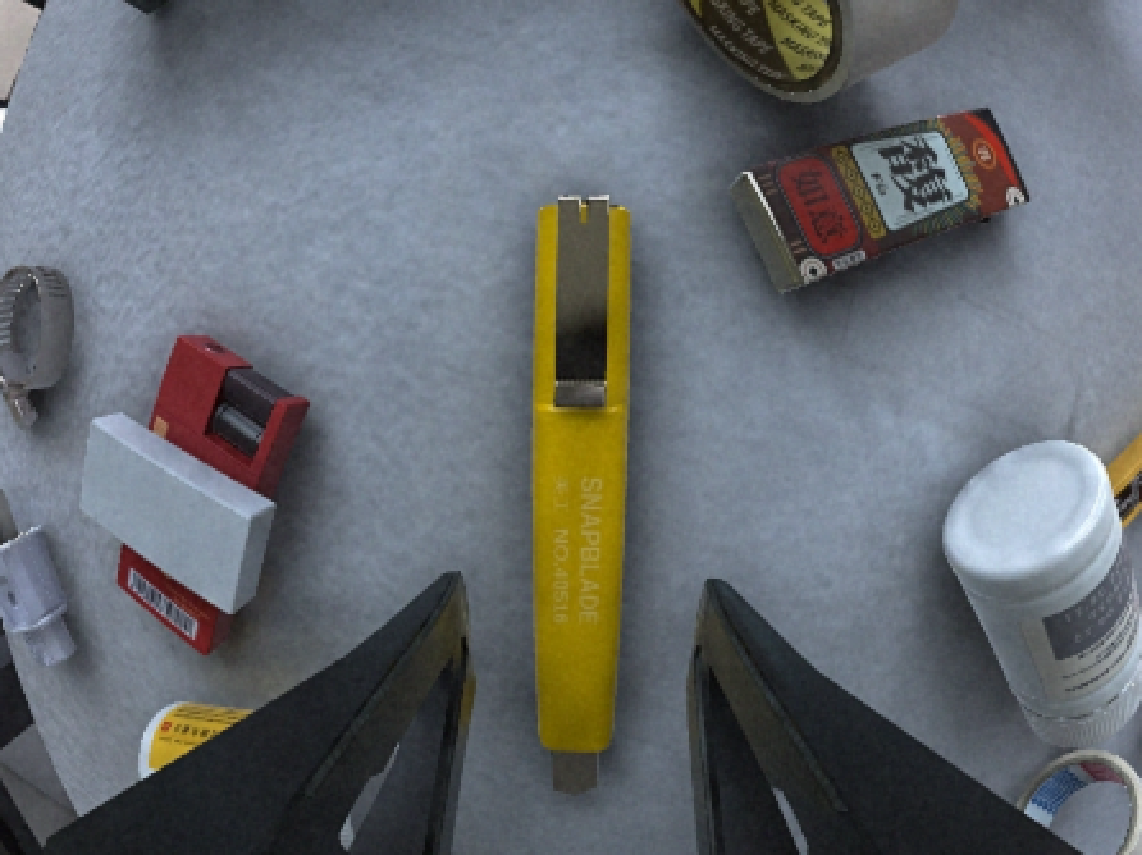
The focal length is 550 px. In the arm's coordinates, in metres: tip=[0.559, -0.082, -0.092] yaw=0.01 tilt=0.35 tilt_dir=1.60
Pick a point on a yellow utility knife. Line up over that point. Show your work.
Yellow utility knife: at (585, 495)
Going straight down, the gripper lands at: (579, 599)
Offset right in the picture ≈ 0.001 m
Offset up in the picture ≈ 0.021 m
Picture right, in the arm's axes = (cos(yaw), sin(yaw)) = (cos(0.01), sin(0.01)) = (1.000, 0.010)
Picture up, in the arm's axes = (-sin(yaw), cos(yaw)) = (-0.010, 1.000)
Move = offset right × picture right + offset up × picture up = 0.001 × (1.000, 0.010) + 0.021 × (-0.010, 1.000) = (0.001, 0.021) m
Target = tip + move = (0.559, -0.082) + (0.001, 0.021) = (0.560, -0.061) m
Distance to move = √(0.001² + 0.021²) = 0.021 m
Already lined up (within 0.02 m)? 0.021 ≥ 0.02, so no
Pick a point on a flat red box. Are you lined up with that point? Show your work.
Flat red box: at (229, 421)
Going straight down, the gripper lands at: (579, 599)
Offset right in the picture ≈ -0.074 m
Offset up in the picture ≈ 0.034 m
Picture right, in the arm's axes = (cos(yaw), sin(yaw)) = (cos(0.01), sin(0.01)) = (1.000, 0.010)
Picture up, in the arm's axes = (-sin(yaw), cos(yaw)) = (-0.010, 1.000)
Move = offset right × picture right + offset up × picture up = -0.074 × (1.000, 0.010) + 0.034 × (-0.010, 1.000) = (-0.074, 0.033) m
Target = tip + move = (0.559, -0.082) + (-0.074, 0.033) = (0.485, -0.049) m
Distance to move = √((-0.074)² + 0.033²) = 0.081 m
Lined up (within 0.02 m)? 0.081 ≥ 0.02, so no
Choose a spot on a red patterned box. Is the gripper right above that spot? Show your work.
Red patterned box: at (866, 218)
Going straight down, the gripper lands at: (579, 599)
Offset right in the picture ≈ 0.053 m
Offset up in the picture ≈ 0.075 m
Picture right, in the arm's axes = (cos(yaw), sin(yaw)) = (cos(0.01), sin(0.01)) = (1.000, 0.010)
Picture up, in the arm's axes = (-sin(yaw), cos(yaw)) = (-0.010, 1.000)
Move = offset right × picture right + offset up × picture up = 0.053 × (1.000, 0.010) + 0.075 × (-0.010, 1.000) = (0.052, 0.076) m
Target = tip + move = (0.559, -0.082) + (0.052, 0.076) = (0.611, -0.006) m
Distance to move = √(0.052² + 0.076²) = 0.092 m
Lined up (within 0.02 m)? 0.092 ≥ 0.02, so no
